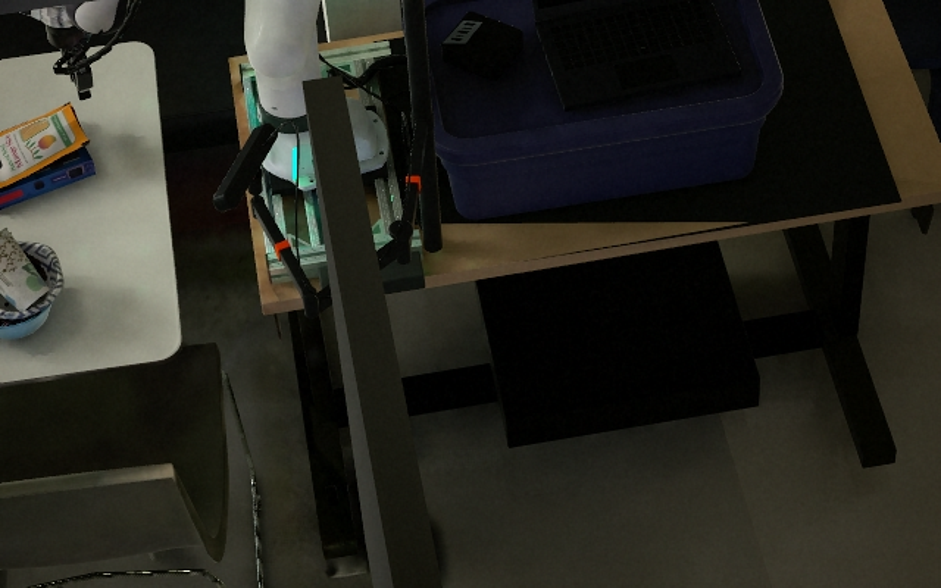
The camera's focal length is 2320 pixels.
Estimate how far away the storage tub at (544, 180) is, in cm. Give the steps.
True span ≈ 52.5 cm
Edge pixels: (451, 187), (756, 144)
Span in pixels = √((756 - 451)² + (187 - 144)²) = 308 px
Distance = focal length × true span / span in pixels = 2320 × 52.5 / 308 = 395.5 cm
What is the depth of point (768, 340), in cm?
464.6
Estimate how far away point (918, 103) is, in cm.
410.1
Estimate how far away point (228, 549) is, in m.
4.46
